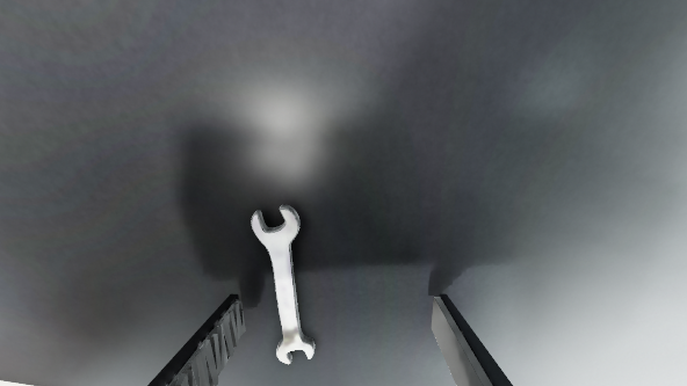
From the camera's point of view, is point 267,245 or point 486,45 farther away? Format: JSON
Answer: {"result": "point 267,245"}
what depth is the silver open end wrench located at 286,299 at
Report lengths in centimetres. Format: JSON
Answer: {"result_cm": 11.9}
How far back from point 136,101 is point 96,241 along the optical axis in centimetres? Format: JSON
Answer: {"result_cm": 2.3}
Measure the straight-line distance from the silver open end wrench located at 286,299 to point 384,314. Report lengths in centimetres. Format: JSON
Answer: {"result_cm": 6.0}
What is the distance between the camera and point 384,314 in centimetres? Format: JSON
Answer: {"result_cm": 13.3}
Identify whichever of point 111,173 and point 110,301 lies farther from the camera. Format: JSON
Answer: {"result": "point 110,301"}
